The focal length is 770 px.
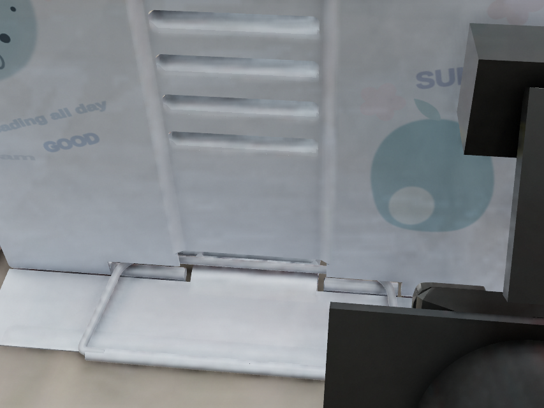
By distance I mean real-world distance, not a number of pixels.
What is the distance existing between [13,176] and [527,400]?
0.205 m

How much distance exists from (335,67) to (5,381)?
0.560 ft

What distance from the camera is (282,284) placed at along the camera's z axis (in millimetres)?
314

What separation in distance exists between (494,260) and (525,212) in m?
0.123

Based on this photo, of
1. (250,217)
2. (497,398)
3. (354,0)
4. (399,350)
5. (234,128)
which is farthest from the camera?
(250,217)

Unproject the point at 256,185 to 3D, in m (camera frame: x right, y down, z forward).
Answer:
(-0.006, -0.007, 0.278)

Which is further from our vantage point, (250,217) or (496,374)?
(250,217)

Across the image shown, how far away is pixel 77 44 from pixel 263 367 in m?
0.133

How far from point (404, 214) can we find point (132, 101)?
0.103 metres

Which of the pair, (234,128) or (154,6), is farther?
(234,128)

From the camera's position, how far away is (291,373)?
286 millimetres

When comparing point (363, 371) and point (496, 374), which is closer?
point (496, 374)

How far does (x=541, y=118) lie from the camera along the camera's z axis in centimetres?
16.5

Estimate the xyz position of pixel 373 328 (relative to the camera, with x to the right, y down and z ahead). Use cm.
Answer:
(2.5, 3.1, 19.3)

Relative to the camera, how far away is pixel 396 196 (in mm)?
270

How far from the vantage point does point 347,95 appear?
242 mm

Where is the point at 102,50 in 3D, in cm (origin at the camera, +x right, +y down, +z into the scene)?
(-5.3, -4.8, 24.2)

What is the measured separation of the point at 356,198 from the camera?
0.274 m

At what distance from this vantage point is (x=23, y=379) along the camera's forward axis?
0.291 meters

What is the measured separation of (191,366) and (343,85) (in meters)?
0.122

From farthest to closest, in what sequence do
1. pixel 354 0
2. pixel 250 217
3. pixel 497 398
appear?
pixel 250 217
pixel 354 0
pixel 497 398

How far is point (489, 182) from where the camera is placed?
0.855 ft

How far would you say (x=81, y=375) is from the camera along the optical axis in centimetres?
29.2
